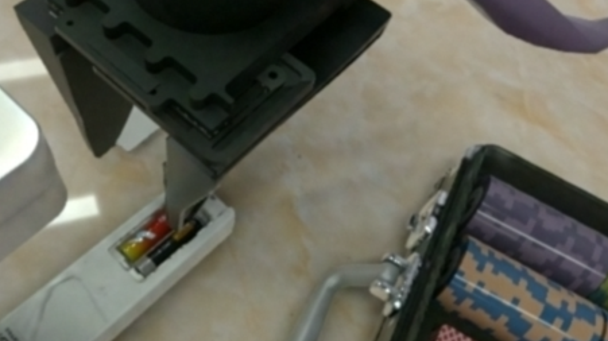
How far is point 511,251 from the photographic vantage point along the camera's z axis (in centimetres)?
28.9

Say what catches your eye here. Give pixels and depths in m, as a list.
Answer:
- white remote control (69, 309): 0.221 m

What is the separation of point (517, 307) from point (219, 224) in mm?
144

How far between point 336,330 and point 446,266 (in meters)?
0.065

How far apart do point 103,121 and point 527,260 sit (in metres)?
0.222

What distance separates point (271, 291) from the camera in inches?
10.78

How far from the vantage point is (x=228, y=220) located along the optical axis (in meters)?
0.264

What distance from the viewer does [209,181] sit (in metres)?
0.167

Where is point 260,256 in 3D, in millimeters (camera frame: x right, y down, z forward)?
(-25, 46, 283)

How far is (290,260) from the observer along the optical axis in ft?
0.938

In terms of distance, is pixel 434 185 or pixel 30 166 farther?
pixel 434 185

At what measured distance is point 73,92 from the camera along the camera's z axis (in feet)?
0.675

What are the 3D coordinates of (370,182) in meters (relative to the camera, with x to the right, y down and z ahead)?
(0.037, 0.008, 0.327)

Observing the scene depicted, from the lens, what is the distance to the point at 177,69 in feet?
0.550

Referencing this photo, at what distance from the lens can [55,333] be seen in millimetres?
214

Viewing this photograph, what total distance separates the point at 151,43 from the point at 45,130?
0.511ft
